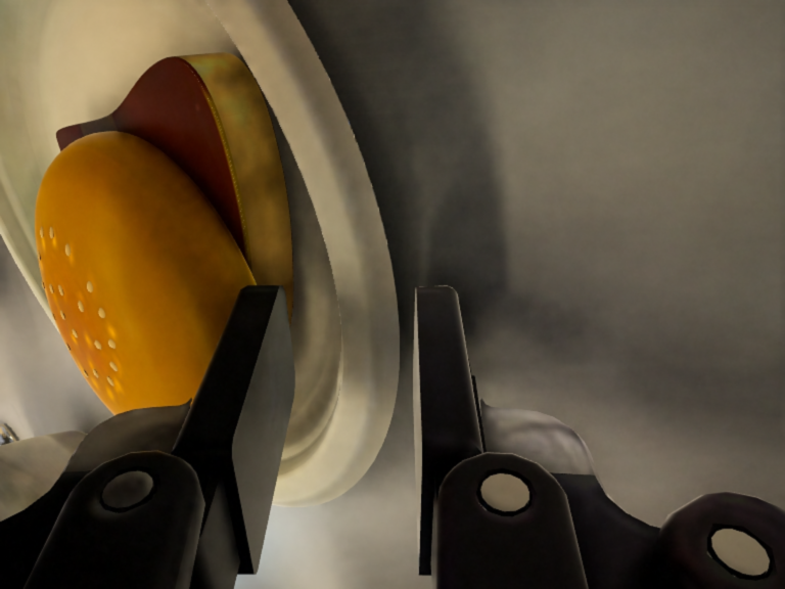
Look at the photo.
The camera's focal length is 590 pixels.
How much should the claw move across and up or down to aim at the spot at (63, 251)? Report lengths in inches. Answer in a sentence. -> Jog 2.2 in left and 0.2 in up.
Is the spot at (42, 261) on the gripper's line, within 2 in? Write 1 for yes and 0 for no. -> 0
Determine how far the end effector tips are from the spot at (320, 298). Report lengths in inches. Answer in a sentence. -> I'd put it at 0.9 in.
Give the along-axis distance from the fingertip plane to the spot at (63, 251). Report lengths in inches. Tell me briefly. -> 0.8 in from the fingertips.
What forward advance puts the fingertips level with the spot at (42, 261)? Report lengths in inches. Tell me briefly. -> Close to 1.1 in.
